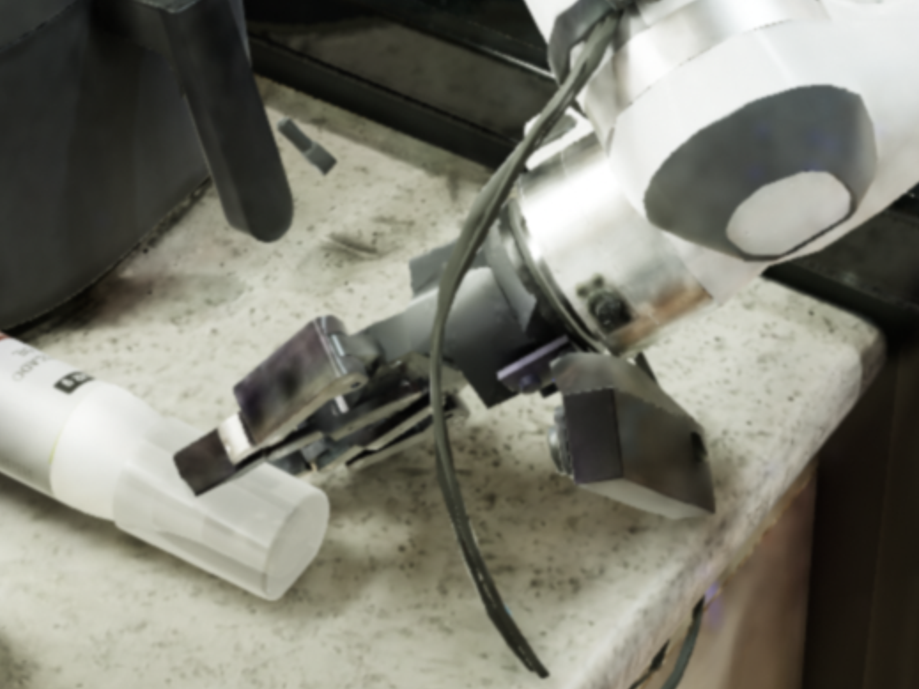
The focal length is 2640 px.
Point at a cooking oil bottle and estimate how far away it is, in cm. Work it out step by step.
Location: (87, 441)
Opposite edges: (75, 508), (132, 394)
Span in pixels = √((132 − 75)² + (508 − 394)²) = 127 px
Real span ≈ 5.3 cm
Depth = focal length × real span ÷ span in pixels = 2640 × 5.3 ÷ 127 = 110.2 cm
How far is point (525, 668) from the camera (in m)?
1.06
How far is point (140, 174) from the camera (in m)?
1.23
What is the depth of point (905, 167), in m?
1.01
